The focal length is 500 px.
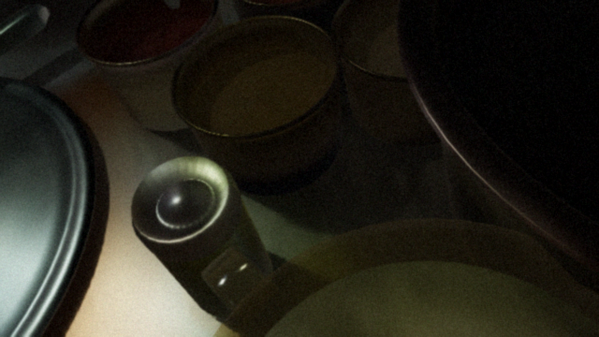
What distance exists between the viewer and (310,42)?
37.7 centimetres

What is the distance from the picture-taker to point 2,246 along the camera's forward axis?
36.6 cm

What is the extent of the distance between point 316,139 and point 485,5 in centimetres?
13.0

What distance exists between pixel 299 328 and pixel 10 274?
0.795 ft

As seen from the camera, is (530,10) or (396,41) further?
(396,41)

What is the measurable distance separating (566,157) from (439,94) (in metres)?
0.065

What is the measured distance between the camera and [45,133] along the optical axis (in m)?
0.437

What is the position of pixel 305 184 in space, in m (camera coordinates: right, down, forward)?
(0.004, 0.012, 0.370)

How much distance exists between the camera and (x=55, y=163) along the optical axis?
1.354ft

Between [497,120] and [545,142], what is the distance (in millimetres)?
23

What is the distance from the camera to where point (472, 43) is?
267mm

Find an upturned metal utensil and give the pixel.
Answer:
(11,27)

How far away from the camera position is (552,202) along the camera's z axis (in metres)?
0.165

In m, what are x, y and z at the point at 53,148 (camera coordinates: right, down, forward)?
(-0.207, -0.017, 0.424)

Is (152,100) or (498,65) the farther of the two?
(152,100)

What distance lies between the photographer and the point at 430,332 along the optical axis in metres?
0.209

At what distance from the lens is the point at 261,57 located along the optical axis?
1.299 feet

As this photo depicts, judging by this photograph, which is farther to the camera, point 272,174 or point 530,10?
point 272,174
